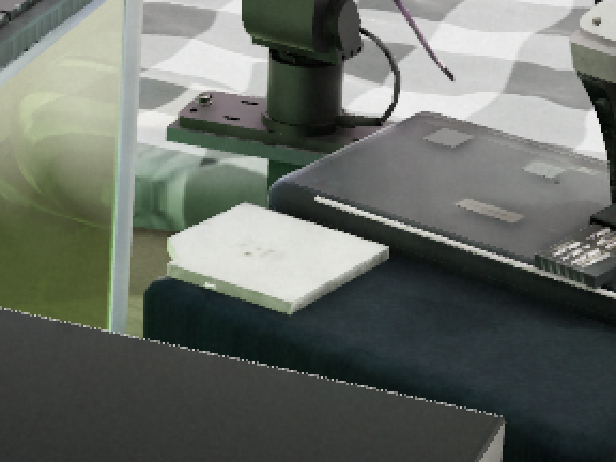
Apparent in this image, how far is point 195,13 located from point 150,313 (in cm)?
94.8

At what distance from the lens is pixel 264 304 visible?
5.479 feet

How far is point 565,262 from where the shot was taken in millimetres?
1678

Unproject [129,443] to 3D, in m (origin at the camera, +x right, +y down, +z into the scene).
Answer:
(-0.086, 0.102, 1.205)

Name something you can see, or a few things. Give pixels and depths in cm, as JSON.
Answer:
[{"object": "white square slab", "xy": [291, 251], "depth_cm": 173.4}, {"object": "dark grey laptop", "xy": [448, 185], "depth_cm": 181.5}]

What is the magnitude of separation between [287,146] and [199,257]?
1.105 feet

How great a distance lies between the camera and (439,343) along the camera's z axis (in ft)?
5.362

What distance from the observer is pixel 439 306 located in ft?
5.532

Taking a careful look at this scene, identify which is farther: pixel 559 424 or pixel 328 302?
pixel 328 302

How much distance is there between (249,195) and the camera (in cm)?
222.8

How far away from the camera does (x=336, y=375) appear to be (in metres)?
1.617

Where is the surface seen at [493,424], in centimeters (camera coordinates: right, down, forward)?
(9.1, 9.6, 124.5)

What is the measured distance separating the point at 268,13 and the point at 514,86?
527 millimetres

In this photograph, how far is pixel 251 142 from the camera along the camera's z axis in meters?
2.040

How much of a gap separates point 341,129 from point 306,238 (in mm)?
307

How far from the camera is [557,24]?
2641mm
